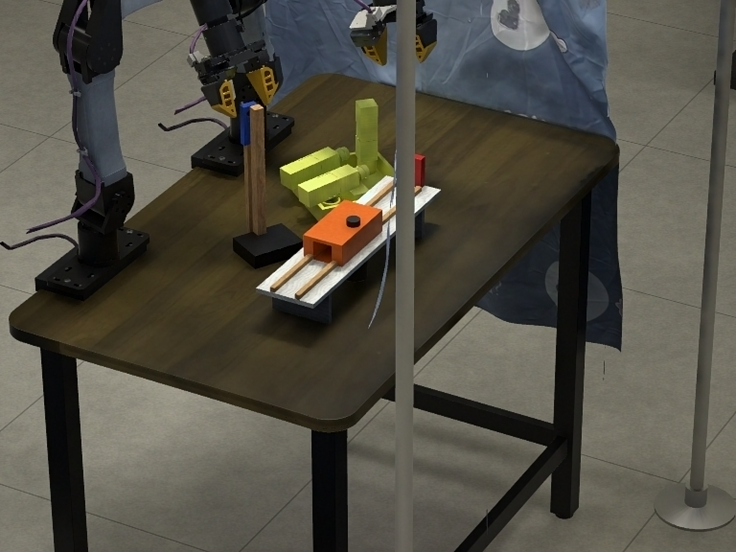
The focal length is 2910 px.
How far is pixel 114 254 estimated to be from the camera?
4522 millimetres

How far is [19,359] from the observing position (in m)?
5.734

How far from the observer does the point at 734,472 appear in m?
5.383

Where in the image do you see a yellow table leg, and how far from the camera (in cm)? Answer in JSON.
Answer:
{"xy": [329, 186], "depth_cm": 467.9}

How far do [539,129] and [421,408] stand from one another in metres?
0.630

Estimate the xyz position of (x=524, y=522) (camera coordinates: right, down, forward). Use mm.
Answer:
(283, 445, 5246)

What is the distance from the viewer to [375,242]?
4509 millimetres

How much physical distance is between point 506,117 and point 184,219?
25.43 inches

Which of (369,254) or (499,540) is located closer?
(369,254)

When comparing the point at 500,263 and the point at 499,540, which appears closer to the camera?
the point at 500,263

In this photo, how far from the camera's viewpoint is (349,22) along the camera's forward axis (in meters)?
5.111

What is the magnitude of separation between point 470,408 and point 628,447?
1.232 ft

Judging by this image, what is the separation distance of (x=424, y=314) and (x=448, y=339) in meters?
1.361

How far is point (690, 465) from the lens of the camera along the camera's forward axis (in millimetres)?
5406

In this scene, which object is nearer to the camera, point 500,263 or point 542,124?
point 500,263

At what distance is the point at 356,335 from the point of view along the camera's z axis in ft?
14.387

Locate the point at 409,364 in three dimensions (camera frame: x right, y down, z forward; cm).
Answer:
(5.7, 12.0, 395.2)

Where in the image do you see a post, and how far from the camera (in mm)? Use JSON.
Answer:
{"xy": [287, 243], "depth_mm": 4580}

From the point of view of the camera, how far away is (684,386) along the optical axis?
5642mm
